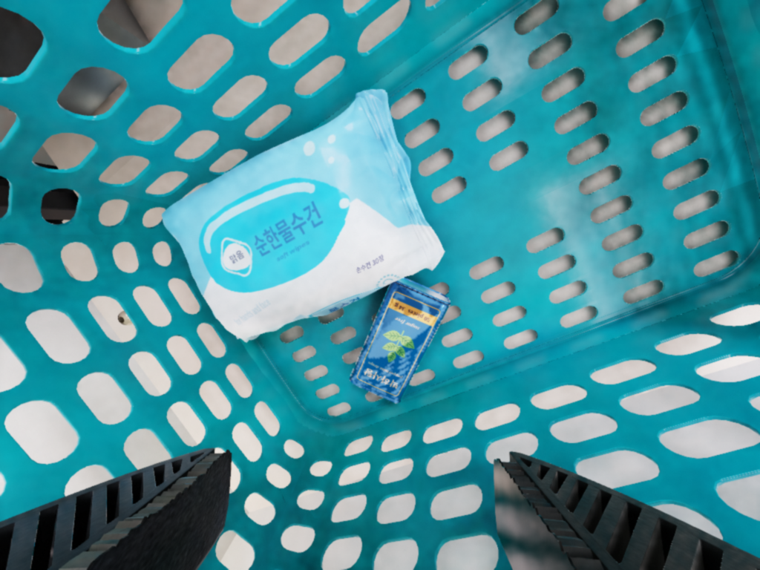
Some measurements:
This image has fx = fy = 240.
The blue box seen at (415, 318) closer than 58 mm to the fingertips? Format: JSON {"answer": false}
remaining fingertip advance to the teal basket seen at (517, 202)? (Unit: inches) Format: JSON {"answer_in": 2.2}
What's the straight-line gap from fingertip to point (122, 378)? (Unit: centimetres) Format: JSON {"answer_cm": 13.1}
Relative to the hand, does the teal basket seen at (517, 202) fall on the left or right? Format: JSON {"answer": "right"}
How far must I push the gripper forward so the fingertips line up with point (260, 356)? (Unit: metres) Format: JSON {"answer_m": 0.117}
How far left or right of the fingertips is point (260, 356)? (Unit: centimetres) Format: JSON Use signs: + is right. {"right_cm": -8.8}
